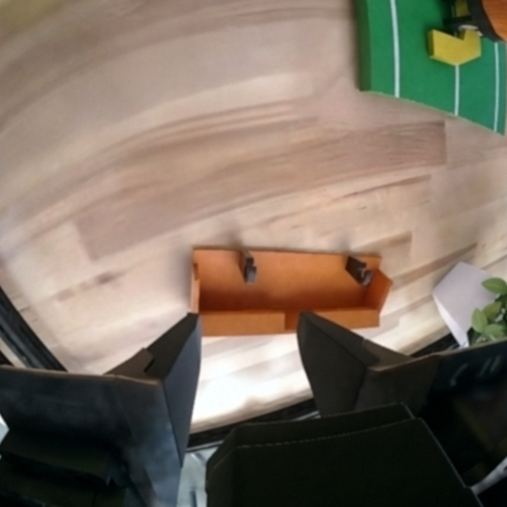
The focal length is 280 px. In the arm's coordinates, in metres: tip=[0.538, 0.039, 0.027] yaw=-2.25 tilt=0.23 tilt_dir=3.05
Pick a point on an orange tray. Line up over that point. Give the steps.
Orange tray: at (237, 275)
Going straight down, the gripper lands at: (222, 238)
Gap right in the picture ≈ 0.009 m
Gap up in the picture ≈ -0.027 m
Picture right, in the arm's axes = (cos(yaw), sin(yaw)) = (cos(-2.25), sin(-2.25)) = (-0.628, -0.778)
Picture up, in the arm's axes = (-sin(yaw), cos(yaw)) = (0.778, -0.628)
Move = gap right × picture right + gap up × picture up = 0.009 × (-0.628, -0.778) + (-0.027) × (0.778, -0.628) = (-0.027, 0.010) m
New position = tip + move = (0.538, 0.039) + (-0.027, 0.010) = (0.511, 0.049) m
Length of the move = √((-0.027)² + 0.010²) = 0.029 m
Lined up already (within 0.02 m)? 0.029 ≥ 0.02, so no
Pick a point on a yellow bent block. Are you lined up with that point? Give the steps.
Yellow bent block: at (443, 49)
Going straight down, the gripper lands at: (222, 238)
Gap right in the picture ≈ 0.146 m
Gap up in the picture ≈ 0.146 m
Picture right, in the arm's axes = (cos(yaw), sin(yaw)) = (cos(-2.25), sin(-2.25)) = (-0.628, -0.778)
Picture up, in the arm's axes = (-sin(yaw), cos(yaw)) = (0.778, -0.628)
Move = gap right × picture right + gap up × picture up = 0.146 × (-0.628, -0.778) + 0.146 × (0.778, -0.628) = (0.022, -0.205) m
New position = tip + move = (0.538, 0.039) + (0.022, -0.205) = (0.560, -0.166) m
Length of the move = √(0.022² + (-0.205)²) = 0.206 m
Lined up (within 0.02 m)? 0.206 ≥ 0.02, so no
